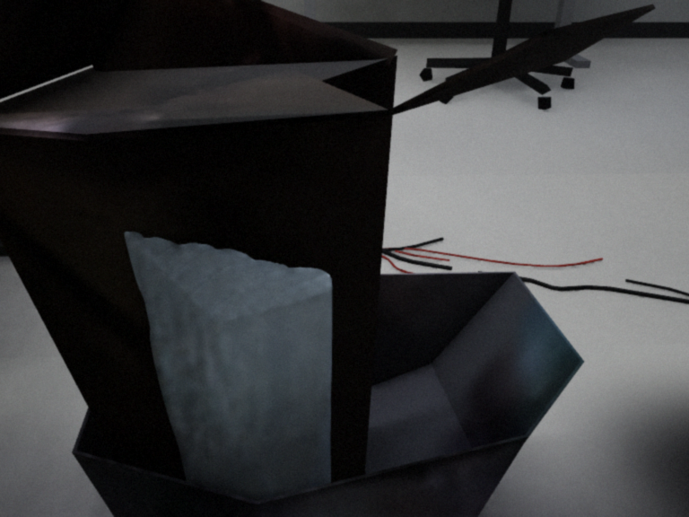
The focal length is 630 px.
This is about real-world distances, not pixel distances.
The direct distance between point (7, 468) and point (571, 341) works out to 90 cm.
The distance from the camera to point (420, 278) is 77 cm.
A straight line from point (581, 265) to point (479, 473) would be 92 cm long.
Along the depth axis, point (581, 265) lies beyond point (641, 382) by 33 cm.
